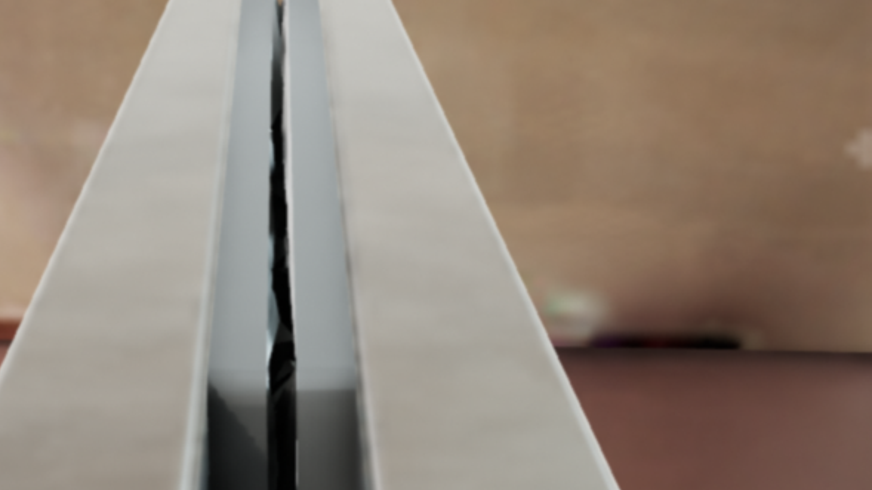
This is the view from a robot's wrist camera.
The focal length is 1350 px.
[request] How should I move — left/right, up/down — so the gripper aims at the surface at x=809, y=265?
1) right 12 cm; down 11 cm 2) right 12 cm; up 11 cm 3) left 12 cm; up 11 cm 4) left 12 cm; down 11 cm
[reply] 1
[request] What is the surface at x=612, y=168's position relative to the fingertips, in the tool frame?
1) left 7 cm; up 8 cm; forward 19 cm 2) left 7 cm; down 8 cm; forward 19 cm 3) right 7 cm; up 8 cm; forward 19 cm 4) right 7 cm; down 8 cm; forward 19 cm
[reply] 4
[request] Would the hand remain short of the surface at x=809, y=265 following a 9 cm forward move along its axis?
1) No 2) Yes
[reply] 2
